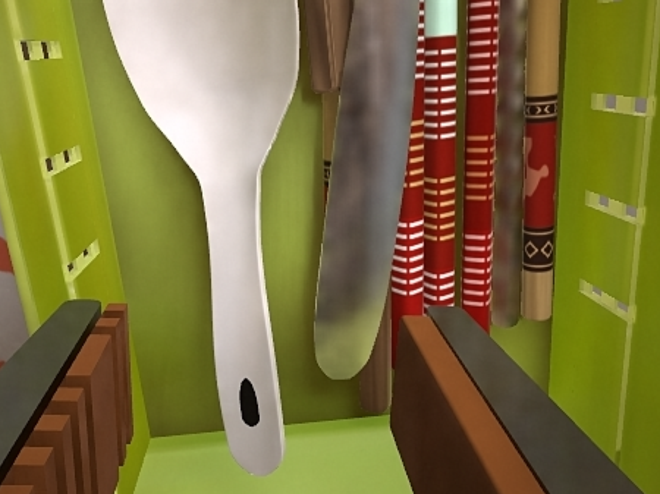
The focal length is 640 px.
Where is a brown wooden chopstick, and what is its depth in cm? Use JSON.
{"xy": [382, 370], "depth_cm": 15.1}
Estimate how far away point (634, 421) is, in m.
0.13
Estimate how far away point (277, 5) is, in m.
0.12
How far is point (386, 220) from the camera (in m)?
0.13
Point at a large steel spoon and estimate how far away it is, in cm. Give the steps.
Pixel: (374, 213)
Edge pixels: (328, 184), (403, 193)
Size in the image = √((403 - 328)² + (193 - 184)²) = 76 px
Real size ≈ 1.6 cm
Depth = focal length × real size / size in the image = 640 × 1.6 / 76 = 13.5 cm
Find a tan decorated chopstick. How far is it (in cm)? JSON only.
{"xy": [547, 47], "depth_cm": 13.0}
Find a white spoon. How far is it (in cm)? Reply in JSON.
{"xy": [216, 47], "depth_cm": 13.2}
